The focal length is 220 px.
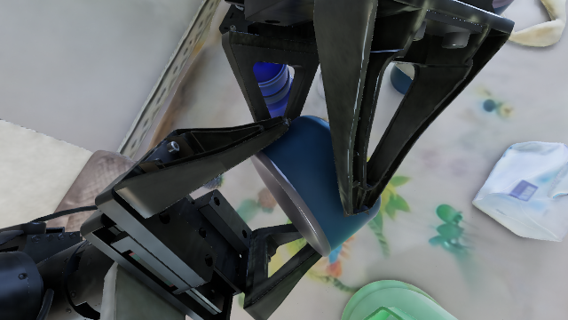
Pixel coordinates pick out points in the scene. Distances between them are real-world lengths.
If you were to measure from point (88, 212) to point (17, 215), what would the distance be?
0.650 ft

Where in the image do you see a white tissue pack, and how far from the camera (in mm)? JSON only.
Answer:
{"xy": [517, 175], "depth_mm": 336}

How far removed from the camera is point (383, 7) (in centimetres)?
4.9

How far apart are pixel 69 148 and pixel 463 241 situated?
1.187 m

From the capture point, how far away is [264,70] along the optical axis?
27.0 cm

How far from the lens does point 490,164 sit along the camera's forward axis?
15.23 inches

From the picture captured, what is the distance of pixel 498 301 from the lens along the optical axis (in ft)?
1.108

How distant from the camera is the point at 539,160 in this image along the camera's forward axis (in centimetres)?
33.2

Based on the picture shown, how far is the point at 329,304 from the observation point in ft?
1.191

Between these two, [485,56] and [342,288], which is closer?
[485,56]

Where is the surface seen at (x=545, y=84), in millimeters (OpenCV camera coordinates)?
(476, -136, 409)

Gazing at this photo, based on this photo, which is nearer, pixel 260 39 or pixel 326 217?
pixel 326 217

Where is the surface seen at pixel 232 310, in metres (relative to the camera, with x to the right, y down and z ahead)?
(-0.086, 0.253, 0.378)

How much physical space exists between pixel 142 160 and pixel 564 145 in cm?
51.7

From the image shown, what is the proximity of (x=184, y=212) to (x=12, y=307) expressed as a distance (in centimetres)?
8.4

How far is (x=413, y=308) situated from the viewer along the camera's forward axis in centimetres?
26.1

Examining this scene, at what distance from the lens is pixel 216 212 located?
0.505ft
